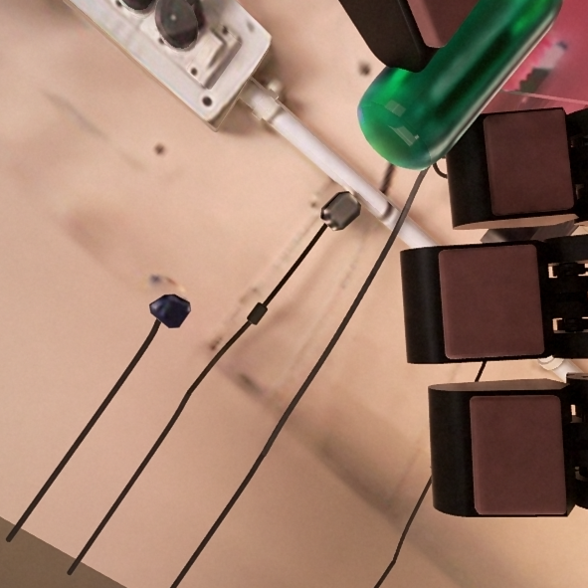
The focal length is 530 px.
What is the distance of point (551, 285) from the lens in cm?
11.9

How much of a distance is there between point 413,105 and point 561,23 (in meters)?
0.102

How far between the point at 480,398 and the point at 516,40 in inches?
3.00

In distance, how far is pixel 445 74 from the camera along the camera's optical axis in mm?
106

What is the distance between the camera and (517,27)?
0.109m

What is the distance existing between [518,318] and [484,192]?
32 mm

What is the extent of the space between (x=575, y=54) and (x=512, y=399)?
121 millimetres

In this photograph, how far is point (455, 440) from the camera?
11.1cm

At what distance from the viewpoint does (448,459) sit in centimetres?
11.1

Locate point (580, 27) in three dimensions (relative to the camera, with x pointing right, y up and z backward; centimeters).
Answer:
(9.2, 8.6, -16.4)

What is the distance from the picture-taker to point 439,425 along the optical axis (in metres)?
0.113

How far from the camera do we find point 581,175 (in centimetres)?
12.8

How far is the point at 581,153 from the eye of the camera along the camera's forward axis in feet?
0.421

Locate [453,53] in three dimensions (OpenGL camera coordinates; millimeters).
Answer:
(33, 49, -106)

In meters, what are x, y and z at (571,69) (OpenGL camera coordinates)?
(0.088, 0.071, -0.161)

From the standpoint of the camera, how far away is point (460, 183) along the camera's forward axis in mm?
126

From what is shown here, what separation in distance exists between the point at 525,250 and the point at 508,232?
0.172 feet

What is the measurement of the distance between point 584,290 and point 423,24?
68 mm
